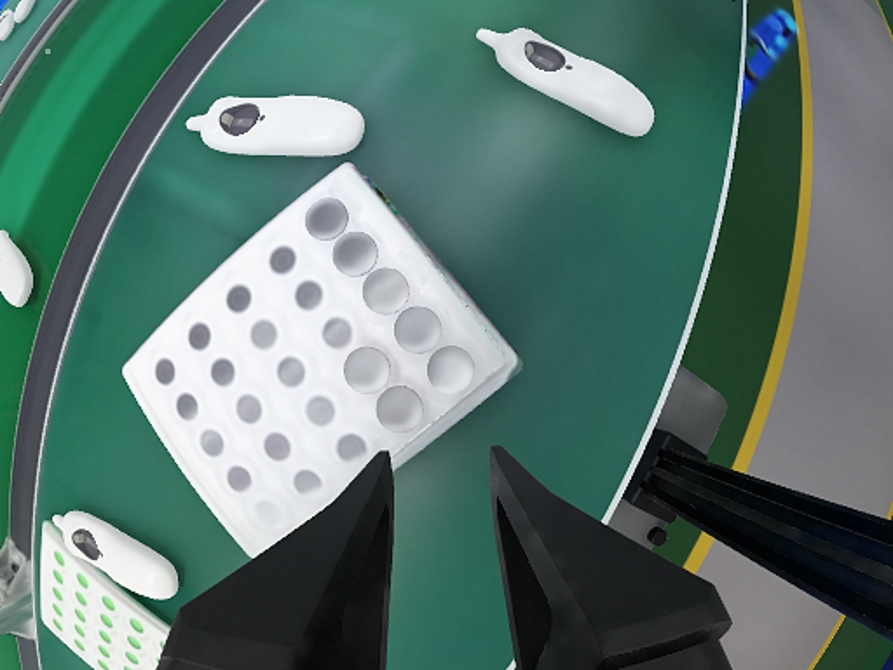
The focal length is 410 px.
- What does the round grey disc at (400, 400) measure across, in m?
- My estimate is 0.020 metres.
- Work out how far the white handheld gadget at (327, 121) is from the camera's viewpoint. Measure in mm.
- 190 millimetres from the camera.
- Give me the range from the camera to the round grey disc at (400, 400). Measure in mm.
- Approximately 169 millimetres.
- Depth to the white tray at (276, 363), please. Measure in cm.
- 17.0 centimetres from the camera.
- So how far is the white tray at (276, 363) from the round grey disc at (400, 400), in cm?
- Looks like 5.7 centimetres.
